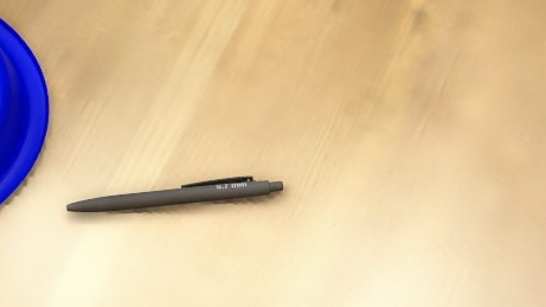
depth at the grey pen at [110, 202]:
6 feet
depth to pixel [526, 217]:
6 feet
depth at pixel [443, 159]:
6 feet
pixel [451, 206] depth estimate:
6 feet
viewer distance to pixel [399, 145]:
6 feet
